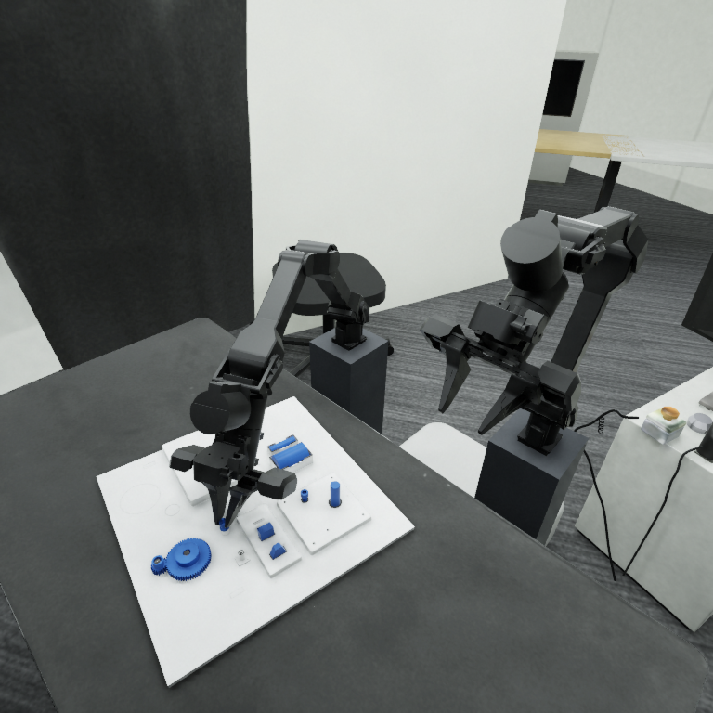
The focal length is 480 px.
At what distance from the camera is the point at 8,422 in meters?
0.931

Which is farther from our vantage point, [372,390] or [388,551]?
[372,390]

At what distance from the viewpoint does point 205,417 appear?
2.036 feet

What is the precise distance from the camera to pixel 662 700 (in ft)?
1.865

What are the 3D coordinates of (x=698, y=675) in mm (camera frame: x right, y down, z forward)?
(422, 393, 591)

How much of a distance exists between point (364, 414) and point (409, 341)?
4.437 feet

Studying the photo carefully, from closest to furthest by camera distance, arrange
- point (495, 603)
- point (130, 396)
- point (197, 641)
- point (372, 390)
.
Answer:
point (197, 641) → point (495, 603) → point (130, 396) → point (372, 390)

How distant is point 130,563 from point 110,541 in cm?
6.2

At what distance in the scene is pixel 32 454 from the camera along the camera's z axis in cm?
86.6

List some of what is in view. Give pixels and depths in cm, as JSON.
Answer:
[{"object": "large blue gear", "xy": [181, 565], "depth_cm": 67.4}, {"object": "large blue cylinder", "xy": [283, 461], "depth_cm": 81.7}]

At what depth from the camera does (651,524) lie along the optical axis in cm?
135.3

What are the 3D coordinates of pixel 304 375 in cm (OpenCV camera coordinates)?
(-25.1, 9.1, 230.0)

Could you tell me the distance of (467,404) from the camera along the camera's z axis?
215.0 cm

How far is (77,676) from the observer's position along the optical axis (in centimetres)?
57.7

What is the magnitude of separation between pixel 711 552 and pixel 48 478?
1517mm

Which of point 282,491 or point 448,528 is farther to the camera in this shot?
point 448,528

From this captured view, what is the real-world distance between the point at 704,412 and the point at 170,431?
1.398m

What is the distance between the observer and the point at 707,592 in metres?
1.265
